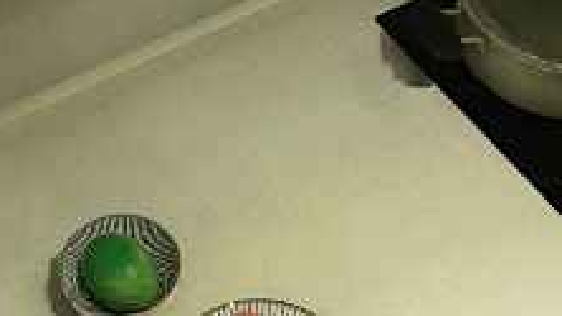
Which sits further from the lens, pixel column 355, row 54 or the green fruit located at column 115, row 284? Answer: pixel column 355, row 54
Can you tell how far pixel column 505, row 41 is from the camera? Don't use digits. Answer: one hundred thirty-four centimetres
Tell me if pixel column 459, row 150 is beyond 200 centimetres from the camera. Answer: no
